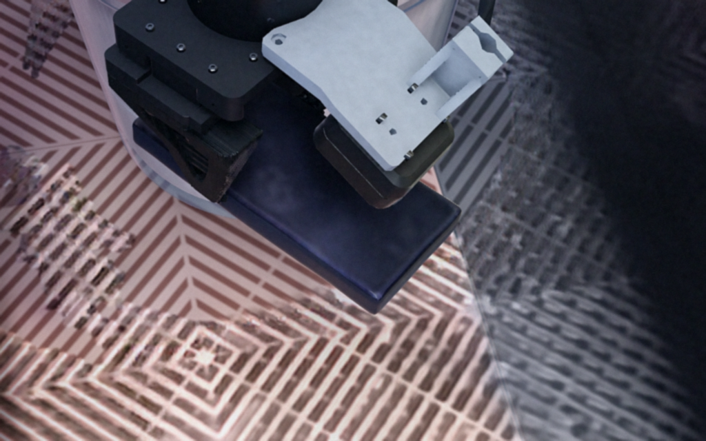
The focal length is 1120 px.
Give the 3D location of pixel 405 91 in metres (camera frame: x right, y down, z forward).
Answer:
(0.019, -0.048, 0.417)

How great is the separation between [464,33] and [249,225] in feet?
0.479

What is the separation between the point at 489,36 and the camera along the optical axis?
41.2 cm

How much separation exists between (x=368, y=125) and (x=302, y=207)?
0.097 metres

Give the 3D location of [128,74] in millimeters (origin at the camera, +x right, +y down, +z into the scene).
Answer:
(-87, -57, 433)

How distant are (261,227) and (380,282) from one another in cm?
6.0

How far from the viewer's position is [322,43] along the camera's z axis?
0.415m

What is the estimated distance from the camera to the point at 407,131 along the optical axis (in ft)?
1.352

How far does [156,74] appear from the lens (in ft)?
1.422

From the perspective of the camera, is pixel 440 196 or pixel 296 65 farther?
pixel 440 196

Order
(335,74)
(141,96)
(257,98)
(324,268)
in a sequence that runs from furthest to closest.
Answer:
1. (257,98)
2. (324,268)
3. (141,96)
4. (335,74)

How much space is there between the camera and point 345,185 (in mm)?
503

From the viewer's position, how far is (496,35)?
41.3 centimetres

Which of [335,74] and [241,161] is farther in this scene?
[241,161]

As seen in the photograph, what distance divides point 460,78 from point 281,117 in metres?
0.129

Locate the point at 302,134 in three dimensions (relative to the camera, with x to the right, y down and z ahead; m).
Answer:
(-0.023, -0.040, 0.517)

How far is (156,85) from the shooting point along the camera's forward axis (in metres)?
0.435

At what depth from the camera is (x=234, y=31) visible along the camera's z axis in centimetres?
42.3

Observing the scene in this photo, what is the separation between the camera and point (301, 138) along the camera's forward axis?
516mm

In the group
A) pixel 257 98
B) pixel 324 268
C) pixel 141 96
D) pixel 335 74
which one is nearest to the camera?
pixel 335 74

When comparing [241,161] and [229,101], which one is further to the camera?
[241,161]
